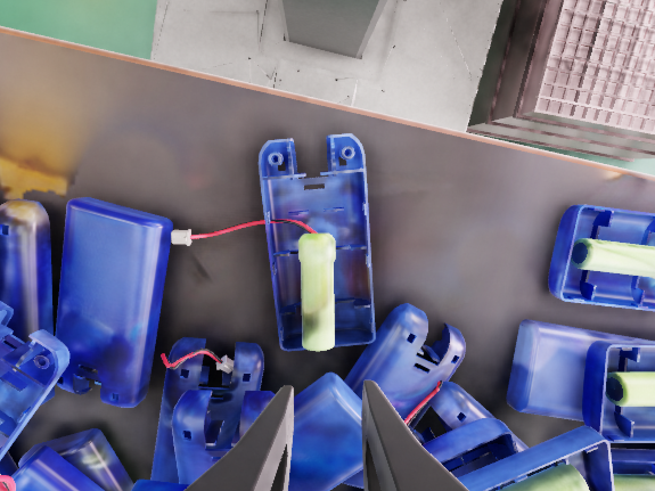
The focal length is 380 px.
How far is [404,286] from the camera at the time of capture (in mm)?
178

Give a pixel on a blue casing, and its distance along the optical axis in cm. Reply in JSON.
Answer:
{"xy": [543, 348], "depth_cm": 17.2}

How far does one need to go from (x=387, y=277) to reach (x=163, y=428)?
121 mm

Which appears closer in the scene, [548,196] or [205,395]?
[205,395]

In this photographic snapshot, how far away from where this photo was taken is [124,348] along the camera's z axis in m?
0.16

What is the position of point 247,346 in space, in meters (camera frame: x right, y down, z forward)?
(-0.037, 0.047, 0.174)

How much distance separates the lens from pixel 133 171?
6.32 inches

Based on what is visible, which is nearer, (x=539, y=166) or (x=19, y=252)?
(x=19, y=252)

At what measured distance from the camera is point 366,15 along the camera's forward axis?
1.372 feet

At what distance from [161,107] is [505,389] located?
0.682 ft

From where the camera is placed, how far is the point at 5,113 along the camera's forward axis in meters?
0.15

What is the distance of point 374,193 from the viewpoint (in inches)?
6.60

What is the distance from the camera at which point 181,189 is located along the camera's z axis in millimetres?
163

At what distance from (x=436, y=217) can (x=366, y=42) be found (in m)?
0.44

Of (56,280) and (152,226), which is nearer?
(152,226)

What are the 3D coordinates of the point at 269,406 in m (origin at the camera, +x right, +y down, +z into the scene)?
(-0.014, 0.040, 0.093)

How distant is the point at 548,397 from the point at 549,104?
0.54 m

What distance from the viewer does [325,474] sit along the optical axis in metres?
0.16
